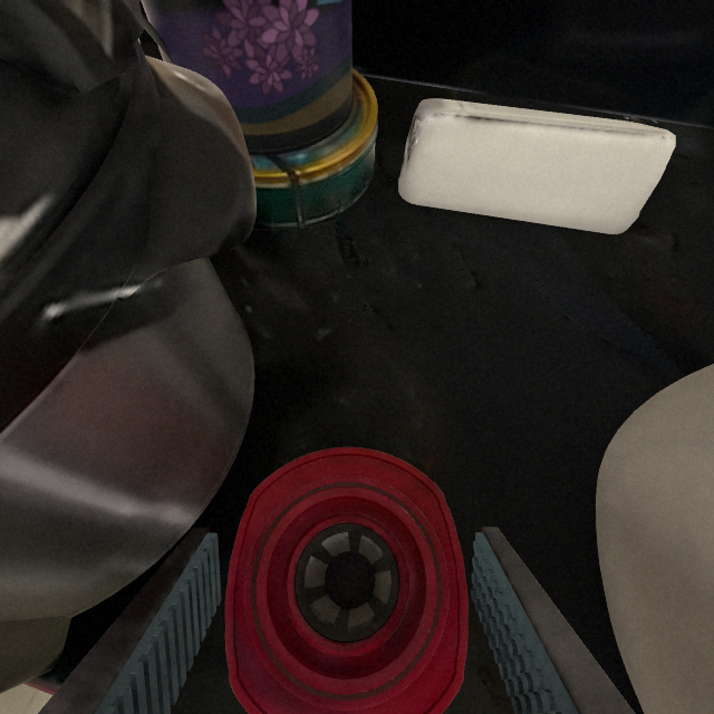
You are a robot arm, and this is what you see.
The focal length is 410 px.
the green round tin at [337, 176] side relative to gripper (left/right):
left
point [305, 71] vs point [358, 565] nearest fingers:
point [358, 565]
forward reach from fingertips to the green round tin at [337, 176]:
23 cm
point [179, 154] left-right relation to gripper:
left
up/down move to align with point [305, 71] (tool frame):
23 cm up
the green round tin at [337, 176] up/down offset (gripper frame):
17 cm up
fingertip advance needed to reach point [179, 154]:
1 cm
